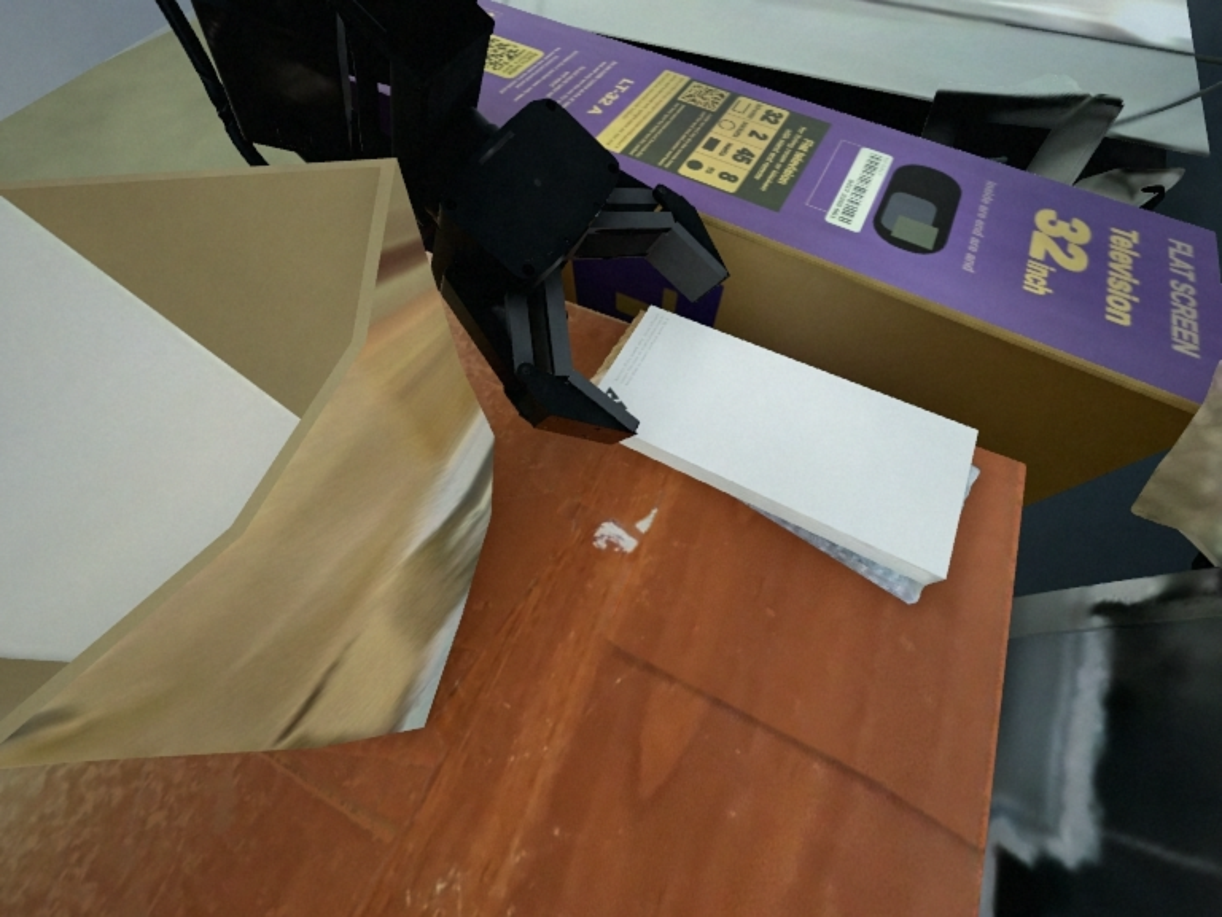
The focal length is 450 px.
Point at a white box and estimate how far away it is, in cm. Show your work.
Pixel: (689, 417)
Edge pixels: (606, 374), (960, 511)
Span in pixels = sqrt((960 - 606)^2 + (511 - 374)^2) = 380 px
True span: about 18.3 cm
Depth = focal length * true span / span in pixels = 450 * 18.3 / 380 = 21.7 cm
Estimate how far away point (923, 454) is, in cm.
22.1
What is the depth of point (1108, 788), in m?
0.175
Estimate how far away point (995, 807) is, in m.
0.217
